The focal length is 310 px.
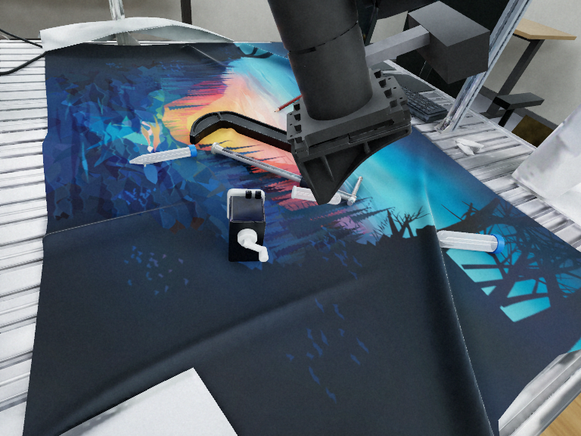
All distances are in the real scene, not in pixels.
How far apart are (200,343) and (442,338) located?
0.291 m

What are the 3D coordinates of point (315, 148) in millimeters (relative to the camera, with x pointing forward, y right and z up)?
(264, 21, 59)

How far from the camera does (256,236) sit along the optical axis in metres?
0.389

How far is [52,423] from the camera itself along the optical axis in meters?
0.273

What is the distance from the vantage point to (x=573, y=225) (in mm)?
623

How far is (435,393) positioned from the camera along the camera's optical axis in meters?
0.346

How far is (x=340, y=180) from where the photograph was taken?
31.2 centimetres

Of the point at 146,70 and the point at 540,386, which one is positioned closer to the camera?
the point at 540,386

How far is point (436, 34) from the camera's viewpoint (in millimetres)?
214

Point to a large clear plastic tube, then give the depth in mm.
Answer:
(461, 242), 497 mm

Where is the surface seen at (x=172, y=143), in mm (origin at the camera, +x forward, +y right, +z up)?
(597, -227, 143)

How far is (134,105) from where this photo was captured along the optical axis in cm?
67.2

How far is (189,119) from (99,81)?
0.834 feet

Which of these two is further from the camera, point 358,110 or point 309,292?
point 309,292

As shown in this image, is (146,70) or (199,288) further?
(146,70)

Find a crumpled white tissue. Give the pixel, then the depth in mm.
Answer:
(467,144), 765 mm

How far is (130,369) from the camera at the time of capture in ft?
1.028

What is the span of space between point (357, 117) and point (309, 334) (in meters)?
0.255

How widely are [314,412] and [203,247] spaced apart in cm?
24.6
